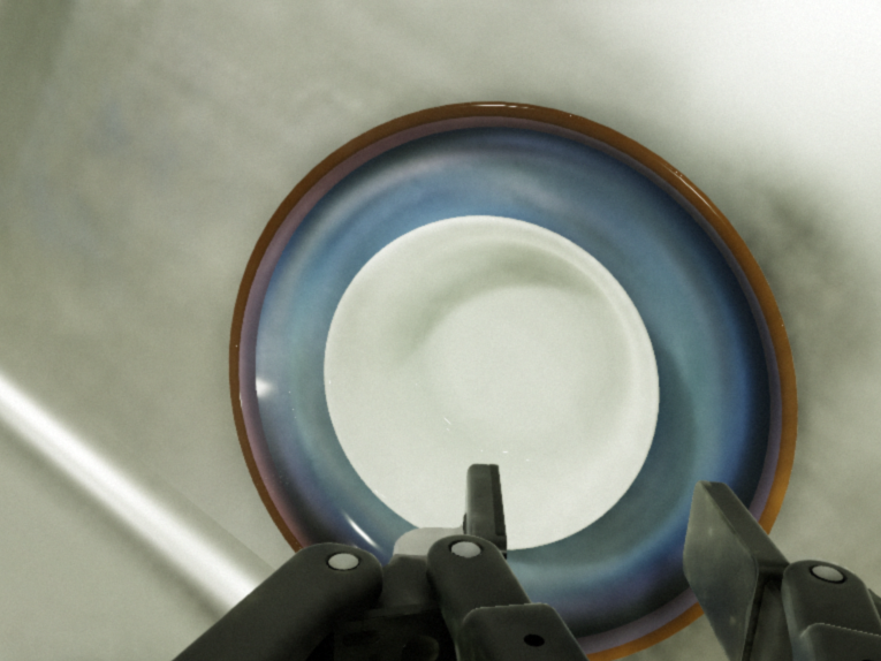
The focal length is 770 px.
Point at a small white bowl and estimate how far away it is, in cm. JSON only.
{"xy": [578, 417], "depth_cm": 29.9}
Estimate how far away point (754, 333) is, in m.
0.264
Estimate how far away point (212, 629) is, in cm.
9.7
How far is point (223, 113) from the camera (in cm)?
32.6
